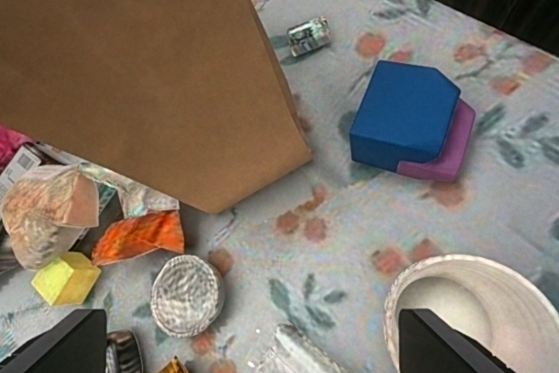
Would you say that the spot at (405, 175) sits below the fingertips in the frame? No.
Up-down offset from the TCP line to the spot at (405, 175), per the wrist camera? Up 38mm.
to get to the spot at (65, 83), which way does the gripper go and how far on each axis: Left 74mm, up 81mm, forward 31mm.
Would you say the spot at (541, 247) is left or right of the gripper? Right.
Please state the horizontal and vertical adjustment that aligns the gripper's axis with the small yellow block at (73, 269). Left 158mm, down 44mm.
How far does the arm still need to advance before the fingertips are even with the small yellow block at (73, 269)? 187mm.
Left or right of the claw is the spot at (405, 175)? Right.
